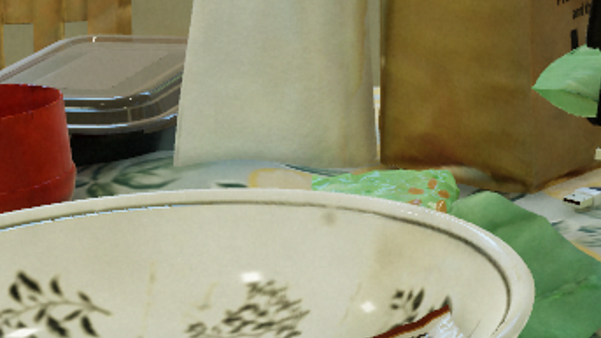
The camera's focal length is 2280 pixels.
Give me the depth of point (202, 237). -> 3.6 feet.
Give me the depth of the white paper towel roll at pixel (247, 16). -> 4.4 feet.
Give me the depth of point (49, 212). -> 3.6 feet.
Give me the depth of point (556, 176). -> 4.4 feet.
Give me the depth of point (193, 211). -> 3.6 feet.
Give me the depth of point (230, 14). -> 4.4 feet.
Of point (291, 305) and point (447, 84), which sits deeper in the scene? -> Point (447, 84).
